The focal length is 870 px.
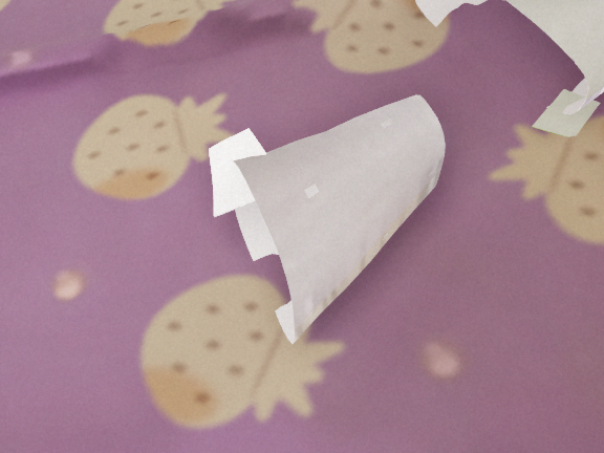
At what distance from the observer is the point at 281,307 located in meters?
0.212

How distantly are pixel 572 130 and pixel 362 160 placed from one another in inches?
2.54

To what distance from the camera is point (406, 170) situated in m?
0.200

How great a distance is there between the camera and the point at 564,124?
0.229 metres

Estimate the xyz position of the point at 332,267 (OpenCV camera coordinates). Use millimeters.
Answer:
(7, 9, 189)

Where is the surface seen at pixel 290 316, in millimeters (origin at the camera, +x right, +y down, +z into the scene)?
(-3, 22, 209)

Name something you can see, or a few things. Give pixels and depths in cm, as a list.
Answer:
- rolled white paper (305, 213): 18.8 cm

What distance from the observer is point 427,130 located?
205mm

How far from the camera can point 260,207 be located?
0.619 ft

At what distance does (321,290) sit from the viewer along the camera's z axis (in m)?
0.190

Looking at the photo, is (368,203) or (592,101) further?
(592,101)

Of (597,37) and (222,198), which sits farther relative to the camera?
(597,37)

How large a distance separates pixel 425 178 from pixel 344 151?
0.88 inches

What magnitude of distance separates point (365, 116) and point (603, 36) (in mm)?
67

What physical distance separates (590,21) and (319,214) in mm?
95

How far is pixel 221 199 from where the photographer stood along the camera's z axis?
0.198 meters

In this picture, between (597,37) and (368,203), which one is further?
(597,37)

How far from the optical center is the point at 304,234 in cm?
18.6
